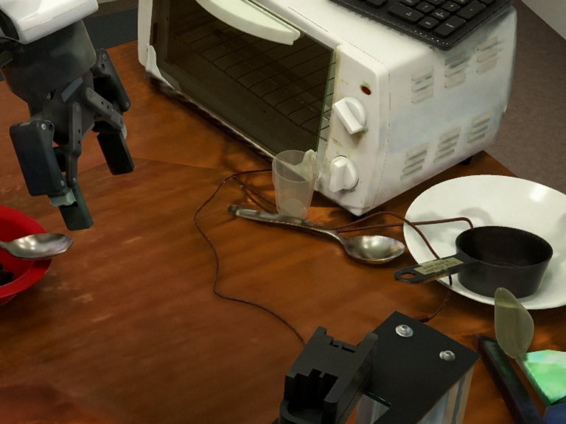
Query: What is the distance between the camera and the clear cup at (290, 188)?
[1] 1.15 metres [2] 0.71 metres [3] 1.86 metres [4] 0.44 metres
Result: 3
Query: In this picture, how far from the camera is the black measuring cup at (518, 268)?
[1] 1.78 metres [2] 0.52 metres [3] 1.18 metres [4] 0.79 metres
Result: 1
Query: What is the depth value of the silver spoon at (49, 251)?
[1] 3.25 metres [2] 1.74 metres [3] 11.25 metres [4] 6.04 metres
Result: 2
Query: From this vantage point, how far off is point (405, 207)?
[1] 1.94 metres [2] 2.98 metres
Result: 1
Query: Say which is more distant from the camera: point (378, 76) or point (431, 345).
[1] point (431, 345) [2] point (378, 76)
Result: 2
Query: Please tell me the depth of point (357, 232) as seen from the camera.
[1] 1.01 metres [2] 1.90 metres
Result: 2
